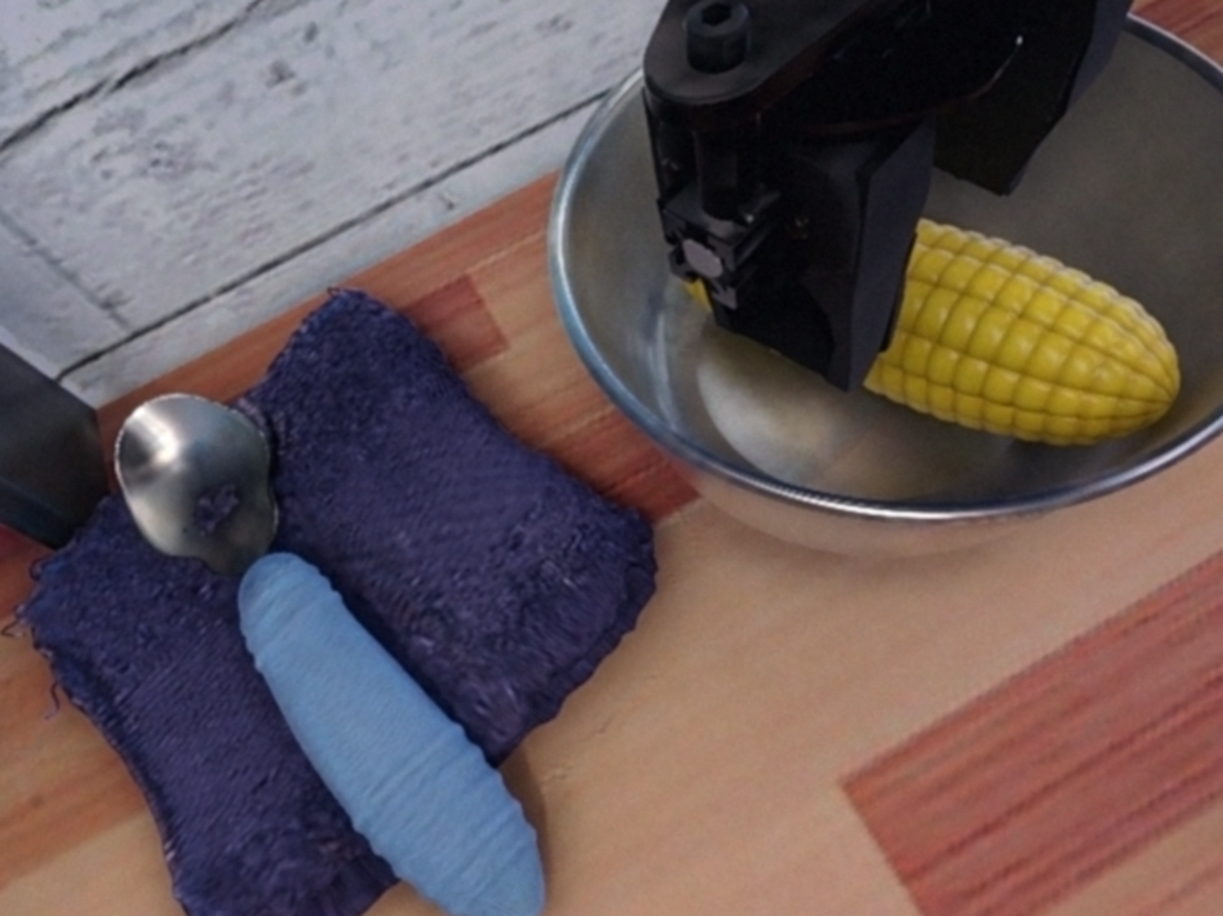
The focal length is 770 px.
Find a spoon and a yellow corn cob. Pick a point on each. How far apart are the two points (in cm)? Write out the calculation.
Spoon: pixel (428, 802), depth: about 12.6 cm
Yellow corn cob: pixel (981, 302), depth: about 12.1 cm
Offset across the image: about 11.9 cm
Depth offset = 12.6 - 12.1 = 0.5 cm
Total distance = sqrt(offset across the image^2 + depth offset^2) = sqrt(11.9^2 + 0.5^2) = 11.9 cm
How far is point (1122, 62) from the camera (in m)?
0.14
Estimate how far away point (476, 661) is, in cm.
14.0
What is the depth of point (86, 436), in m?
0.19
